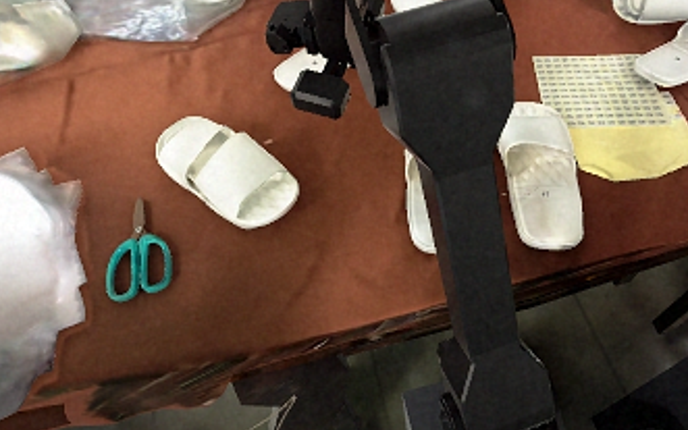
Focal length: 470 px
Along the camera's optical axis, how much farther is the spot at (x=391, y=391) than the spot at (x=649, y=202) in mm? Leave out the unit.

651

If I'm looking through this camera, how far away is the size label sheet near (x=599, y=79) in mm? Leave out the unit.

697

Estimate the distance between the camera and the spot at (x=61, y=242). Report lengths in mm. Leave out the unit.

648

